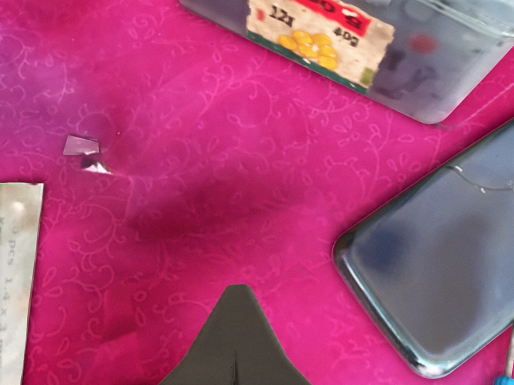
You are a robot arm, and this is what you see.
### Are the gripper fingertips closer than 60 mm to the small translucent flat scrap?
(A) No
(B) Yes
(A)

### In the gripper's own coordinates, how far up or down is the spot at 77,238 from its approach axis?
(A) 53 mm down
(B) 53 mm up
(A)

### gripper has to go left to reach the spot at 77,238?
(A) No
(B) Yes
(B)

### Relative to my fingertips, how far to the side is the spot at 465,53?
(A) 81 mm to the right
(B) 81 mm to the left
(A)

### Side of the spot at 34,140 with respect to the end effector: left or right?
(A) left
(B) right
(A)

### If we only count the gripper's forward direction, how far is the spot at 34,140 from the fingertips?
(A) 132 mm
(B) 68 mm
(A)

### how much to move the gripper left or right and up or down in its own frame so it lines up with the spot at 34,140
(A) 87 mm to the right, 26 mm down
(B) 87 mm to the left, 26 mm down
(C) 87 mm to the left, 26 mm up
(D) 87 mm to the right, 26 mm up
(B)

